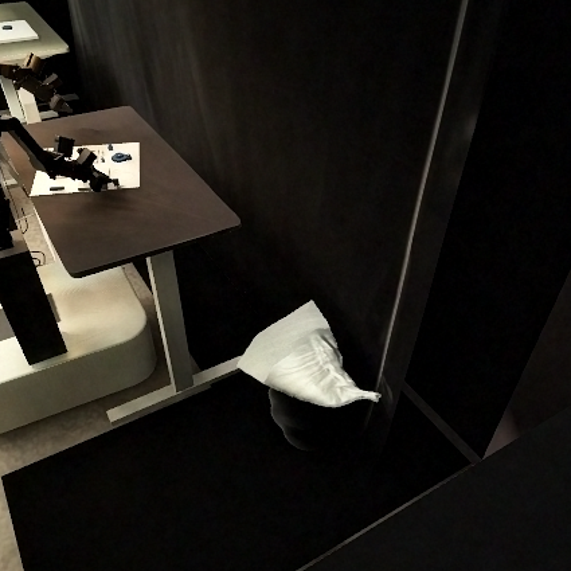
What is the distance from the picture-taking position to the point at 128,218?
6.230 ft

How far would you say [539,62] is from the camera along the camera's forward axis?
137.0 centimetres

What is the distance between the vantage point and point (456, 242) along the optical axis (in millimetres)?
1813

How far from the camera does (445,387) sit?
2106mm

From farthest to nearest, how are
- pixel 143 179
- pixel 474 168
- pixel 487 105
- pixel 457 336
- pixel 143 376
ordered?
pixel 143 376 > pixel 143 179 > pixel 457 336 > pixel 474 168 > pixel 487 105

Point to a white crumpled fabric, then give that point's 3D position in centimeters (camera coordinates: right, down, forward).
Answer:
(315,363), at (10.1, 26.5, 180.1)

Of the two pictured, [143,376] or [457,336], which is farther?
[143,376]

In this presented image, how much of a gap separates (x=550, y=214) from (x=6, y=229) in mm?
1606

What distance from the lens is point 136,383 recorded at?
2246 millimetres

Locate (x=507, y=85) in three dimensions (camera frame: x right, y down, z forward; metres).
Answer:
(0.594, -0.531, 1.469)

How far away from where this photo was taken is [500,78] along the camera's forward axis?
1.48 m

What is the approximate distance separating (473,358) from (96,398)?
4.872ft

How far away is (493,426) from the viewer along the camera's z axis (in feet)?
6.30

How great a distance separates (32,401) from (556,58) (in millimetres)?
2016

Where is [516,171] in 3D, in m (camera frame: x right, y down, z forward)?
(0.648, -0.316, 1.520)

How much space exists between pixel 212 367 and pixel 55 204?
2.980ft

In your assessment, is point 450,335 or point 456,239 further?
point 450,335

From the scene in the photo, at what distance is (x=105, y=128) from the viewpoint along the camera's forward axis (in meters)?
2.47
